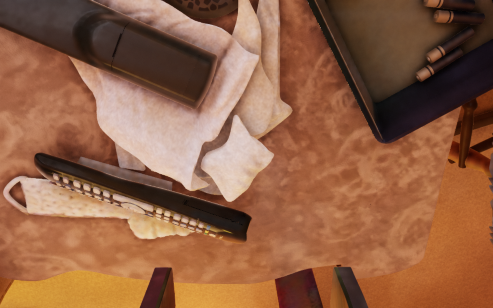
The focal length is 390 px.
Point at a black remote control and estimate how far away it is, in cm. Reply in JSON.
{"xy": [89, 43], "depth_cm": 31.4}
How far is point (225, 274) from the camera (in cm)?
47.7
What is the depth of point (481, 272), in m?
1.26
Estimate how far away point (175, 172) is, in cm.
33.1
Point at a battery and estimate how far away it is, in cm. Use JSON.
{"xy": [447, 19], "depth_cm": 34.8}
